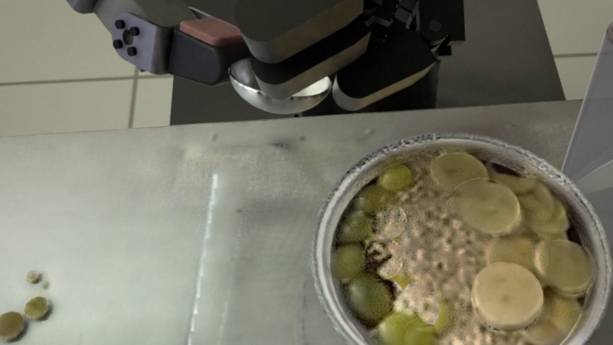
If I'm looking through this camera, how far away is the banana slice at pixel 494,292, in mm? 338 mm
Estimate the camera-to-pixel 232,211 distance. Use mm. 455 mm
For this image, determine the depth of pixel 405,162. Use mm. 397 mm
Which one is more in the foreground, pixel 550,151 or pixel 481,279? pixel 481,279
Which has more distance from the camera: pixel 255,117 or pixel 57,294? pixel 255,117
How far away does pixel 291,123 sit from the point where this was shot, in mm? 490 mm
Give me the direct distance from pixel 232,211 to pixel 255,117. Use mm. 601 mm
